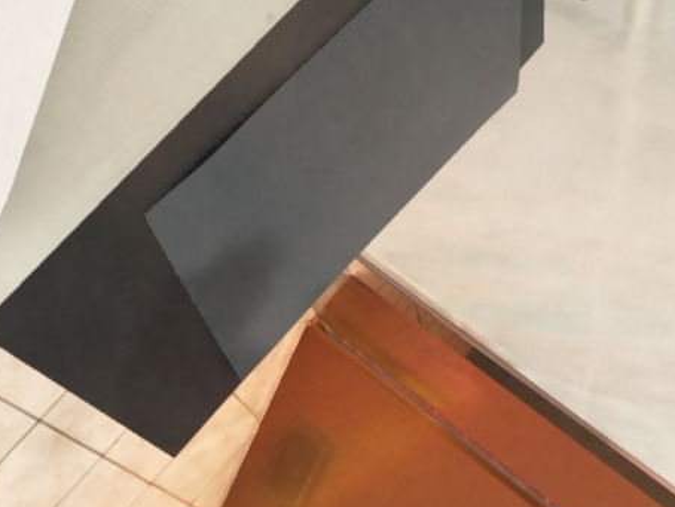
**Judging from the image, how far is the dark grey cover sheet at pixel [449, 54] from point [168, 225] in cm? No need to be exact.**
23

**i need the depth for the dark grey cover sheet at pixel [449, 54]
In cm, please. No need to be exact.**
63

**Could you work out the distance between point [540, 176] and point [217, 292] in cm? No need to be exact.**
49

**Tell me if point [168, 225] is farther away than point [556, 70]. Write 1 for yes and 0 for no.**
0

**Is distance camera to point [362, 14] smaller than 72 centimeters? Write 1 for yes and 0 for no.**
1

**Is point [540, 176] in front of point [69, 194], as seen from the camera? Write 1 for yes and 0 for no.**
0

